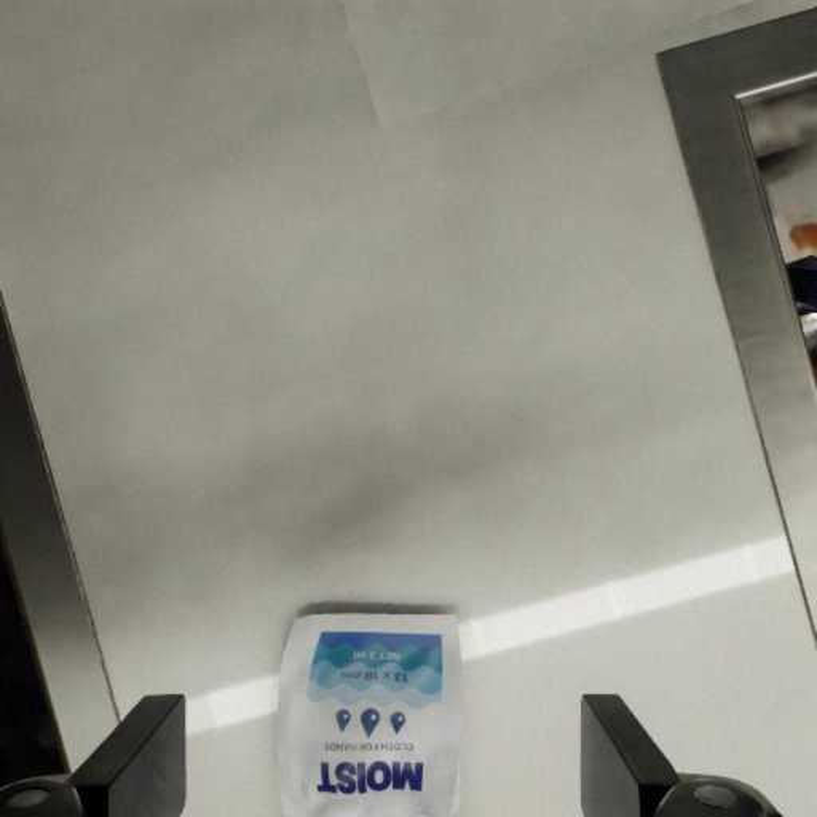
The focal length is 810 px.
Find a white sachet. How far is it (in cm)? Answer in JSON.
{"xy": [378, 744], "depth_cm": 20.8}
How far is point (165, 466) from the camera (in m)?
0.214
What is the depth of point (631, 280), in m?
0.212
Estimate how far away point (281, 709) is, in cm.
21.0
